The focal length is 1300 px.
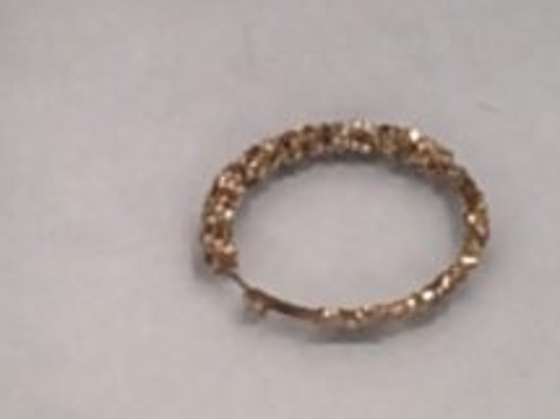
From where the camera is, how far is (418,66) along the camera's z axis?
243mm

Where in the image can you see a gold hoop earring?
[321, 134]

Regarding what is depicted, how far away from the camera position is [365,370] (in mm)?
191

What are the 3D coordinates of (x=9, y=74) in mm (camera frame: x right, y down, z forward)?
(-53, -26, 249)

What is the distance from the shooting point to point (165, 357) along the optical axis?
195mm

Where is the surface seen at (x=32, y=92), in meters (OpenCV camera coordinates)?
(-0.047, -0.022, 0.245)

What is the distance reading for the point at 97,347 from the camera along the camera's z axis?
0.647ft

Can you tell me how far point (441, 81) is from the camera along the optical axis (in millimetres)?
239

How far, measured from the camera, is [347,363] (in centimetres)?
19.3

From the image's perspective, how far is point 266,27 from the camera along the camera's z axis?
0.835 feet

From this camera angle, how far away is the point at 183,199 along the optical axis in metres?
0.220
